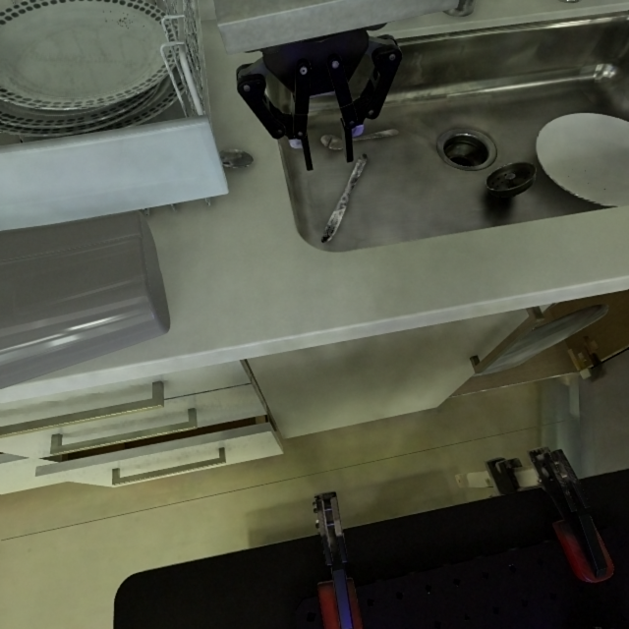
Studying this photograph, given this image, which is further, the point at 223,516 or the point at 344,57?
the point at 223,516

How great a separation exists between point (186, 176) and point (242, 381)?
0.30m

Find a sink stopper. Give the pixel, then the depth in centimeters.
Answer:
[510, 181], 68.9 centimeters

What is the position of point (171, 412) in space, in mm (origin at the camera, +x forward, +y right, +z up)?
(678, -240, -164)

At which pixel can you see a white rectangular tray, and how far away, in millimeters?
(38,178), 413 millimeters

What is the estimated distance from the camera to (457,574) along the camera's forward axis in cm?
34.5

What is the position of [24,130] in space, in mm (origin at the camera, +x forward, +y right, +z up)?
(478, -344, 218)

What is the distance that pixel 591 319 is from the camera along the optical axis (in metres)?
0.89

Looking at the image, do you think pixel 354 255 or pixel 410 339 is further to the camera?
pixel 410 339

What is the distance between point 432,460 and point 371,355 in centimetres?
70.6

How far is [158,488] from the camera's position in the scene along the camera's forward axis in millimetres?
1155

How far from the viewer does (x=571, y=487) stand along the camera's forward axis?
0.35 meters

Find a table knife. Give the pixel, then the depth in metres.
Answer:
(362, 159), 0.740 metres

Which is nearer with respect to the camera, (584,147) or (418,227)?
(418,227)

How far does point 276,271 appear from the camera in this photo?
47.7 cm

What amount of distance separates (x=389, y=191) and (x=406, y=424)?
0.77 meters

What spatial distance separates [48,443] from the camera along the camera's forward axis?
2.313 ft

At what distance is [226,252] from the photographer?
0.49 metres

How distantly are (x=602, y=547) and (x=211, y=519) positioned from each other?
100.9 centimetres

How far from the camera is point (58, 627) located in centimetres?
101.5
